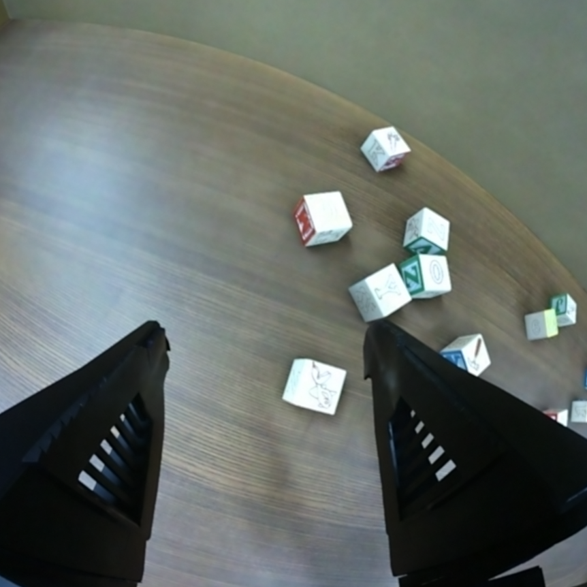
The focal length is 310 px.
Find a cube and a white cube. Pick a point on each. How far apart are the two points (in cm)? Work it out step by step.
Cube: at (378, 302), depth ≈ 20.9 cm
White cube: at (321, 210), depth ≈ 21.7 cm
Gap across the image ≈ 7.7 cm
Depth gap = 21.7 − 20.9 = 0.8 cm
Distance = √(gap across the image² + depth gap²) = √(7.7² + 0.8²) = 7.7 cm
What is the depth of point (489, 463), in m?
0.035
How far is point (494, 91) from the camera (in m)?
0.197
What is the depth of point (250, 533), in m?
0.184
